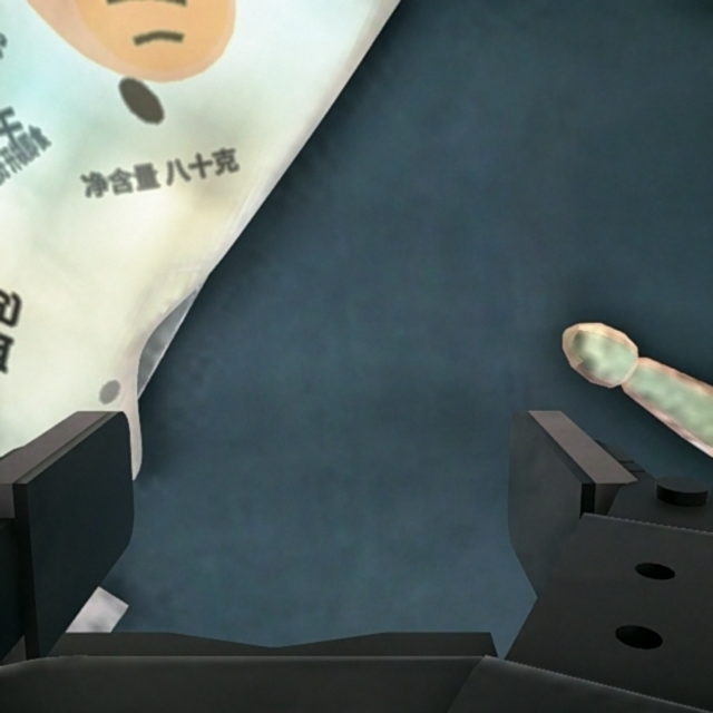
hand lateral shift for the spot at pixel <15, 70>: 0.07 metres to the left.
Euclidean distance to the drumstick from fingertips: 0.09 metres.
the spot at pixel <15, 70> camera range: 0.16 metres.
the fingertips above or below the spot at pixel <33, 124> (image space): Below.
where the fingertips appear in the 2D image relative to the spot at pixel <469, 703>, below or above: Above.
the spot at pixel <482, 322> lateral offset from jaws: 0.04 metres to the right.
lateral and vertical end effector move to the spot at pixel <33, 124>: 0.06 metres to the left and 0.06 metres up.
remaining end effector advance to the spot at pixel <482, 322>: 0.08 metres.
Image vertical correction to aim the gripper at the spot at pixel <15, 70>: Up.
